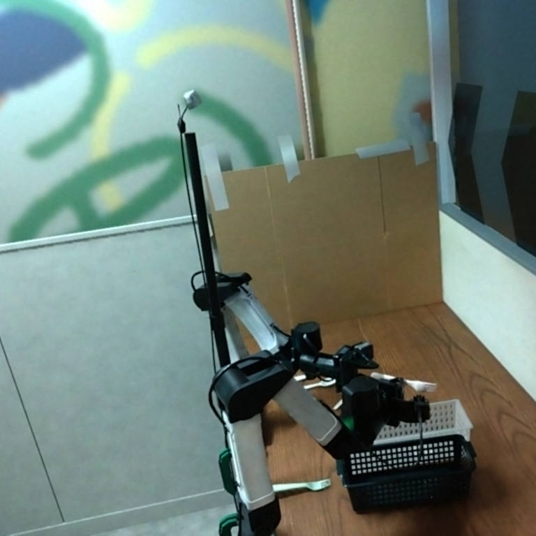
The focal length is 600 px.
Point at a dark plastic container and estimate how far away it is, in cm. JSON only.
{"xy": [418, 490], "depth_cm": 129.2}
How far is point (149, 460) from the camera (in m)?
2.30
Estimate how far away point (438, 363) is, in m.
1.86
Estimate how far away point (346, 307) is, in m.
2.20
